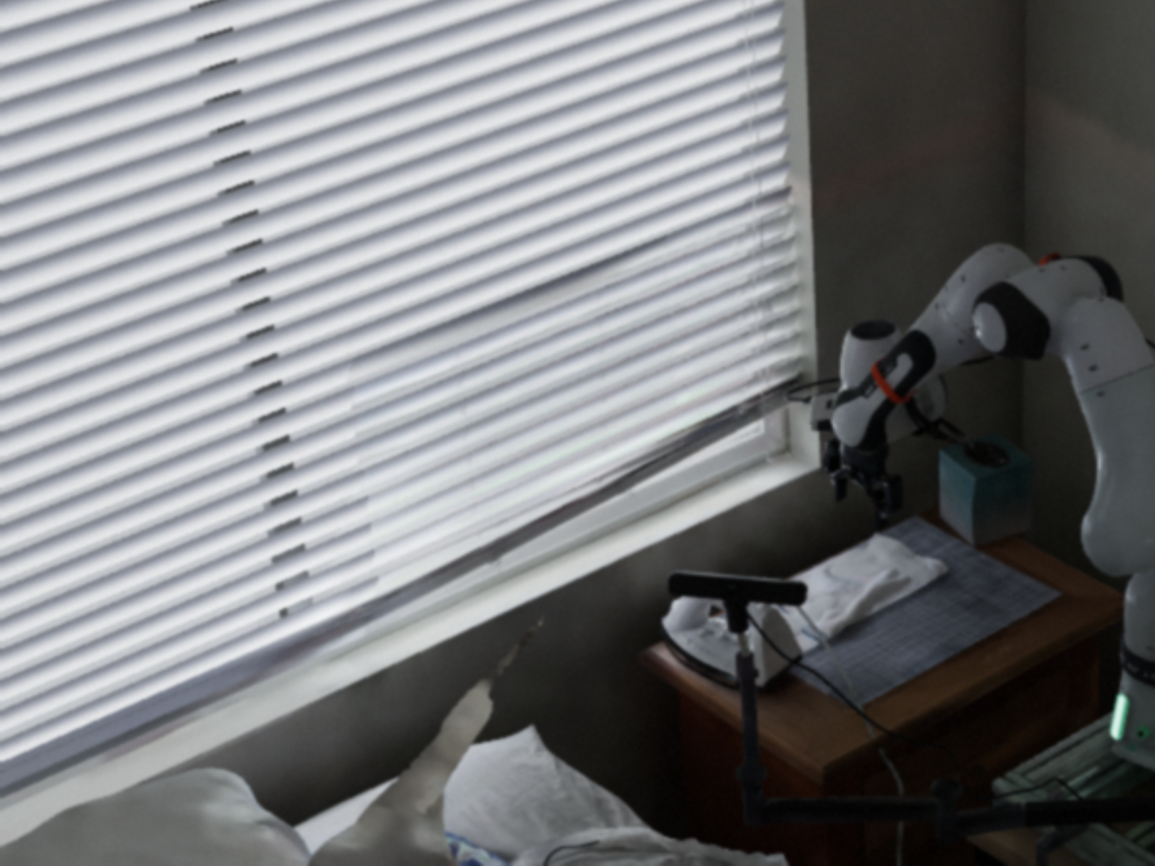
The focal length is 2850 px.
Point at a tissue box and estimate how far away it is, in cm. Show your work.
Pixel: (985, 472)
Endpoints: (987, 434), (987, 543)
Apparent span = 543 − 434 = 109 px
Actual span ≈ 17.9 cm
Distance = focal length × actual span ÷ apparent span = 2850 × 17.9 ÷ 109 = 468.0 cm
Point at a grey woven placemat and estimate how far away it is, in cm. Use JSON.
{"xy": [913, 626], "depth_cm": 439.4}
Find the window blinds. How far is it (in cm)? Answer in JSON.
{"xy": [216, 680], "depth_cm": 400.1}
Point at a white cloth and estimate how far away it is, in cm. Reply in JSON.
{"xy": [831, 602], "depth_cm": 444.1}
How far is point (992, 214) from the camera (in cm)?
465.6
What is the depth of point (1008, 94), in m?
4.576
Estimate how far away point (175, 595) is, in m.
3.927
